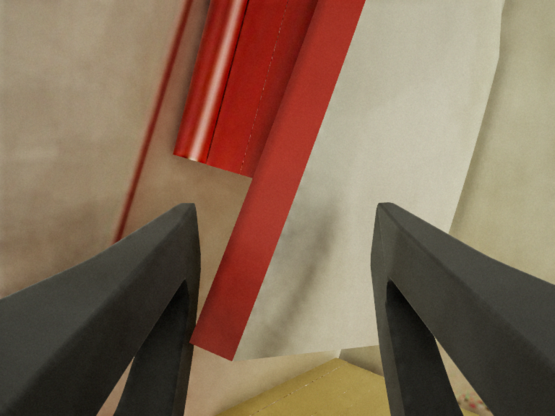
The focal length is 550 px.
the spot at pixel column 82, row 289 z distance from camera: 5.5cm.
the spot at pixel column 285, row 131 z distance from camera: 8.7cm.
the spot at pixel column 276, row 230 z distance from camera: 8.4cm.
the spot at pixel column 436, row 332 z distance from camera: 6.5cm.
